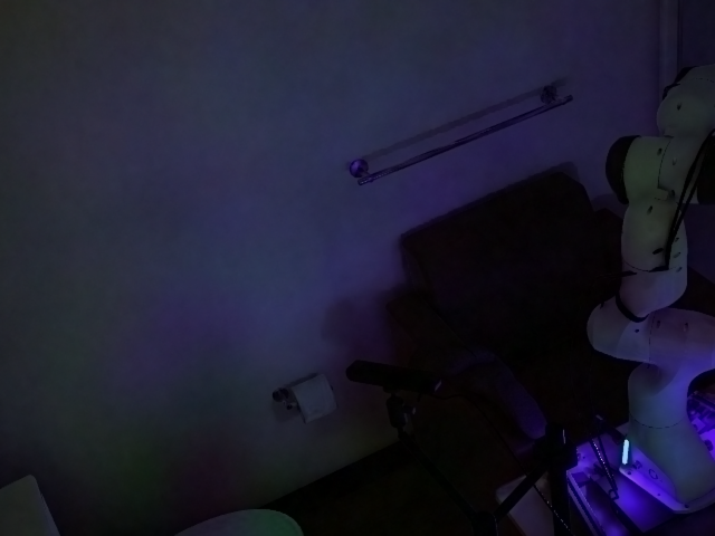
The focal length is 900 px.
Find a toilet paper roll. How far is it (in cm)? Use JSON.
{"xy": [314, 407], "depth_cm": 260.1}
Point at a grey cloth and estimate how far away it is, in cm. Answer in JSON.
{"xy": [486, 379], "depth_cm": 220.9}
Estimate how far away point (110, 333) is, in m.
2.35
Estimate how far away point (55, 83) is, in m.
2.00
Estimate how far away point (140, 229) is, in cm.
225.2
